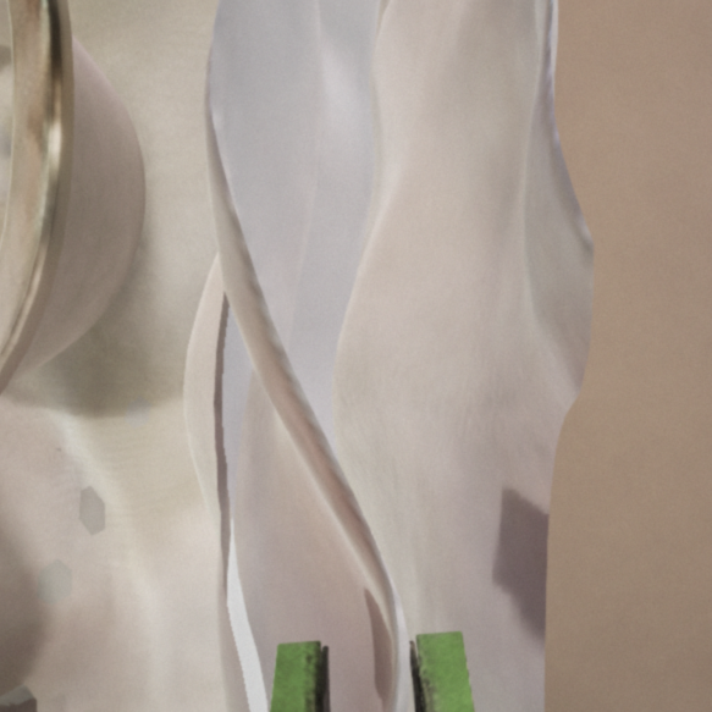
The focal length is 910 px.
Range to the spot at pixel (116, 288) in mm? 462 millimetres.
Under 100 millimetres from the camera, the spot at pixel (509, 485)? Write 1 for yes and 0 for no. 0
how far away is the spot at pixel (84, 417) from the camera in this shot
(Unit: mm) I'd estimate 485 millimetres.
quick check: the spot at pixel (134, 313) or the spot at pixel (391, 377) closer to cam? It's the spot at pixel (391, 377).
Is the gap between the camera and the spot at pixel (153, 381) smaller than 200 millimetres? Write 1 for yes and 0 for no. 0
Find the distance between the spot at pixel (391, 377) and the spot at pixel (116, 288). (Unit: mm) That's roughly 236 millimetres.
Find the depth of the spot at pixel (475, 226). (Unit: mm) Roughly 255 millimetres from the viewpoint.
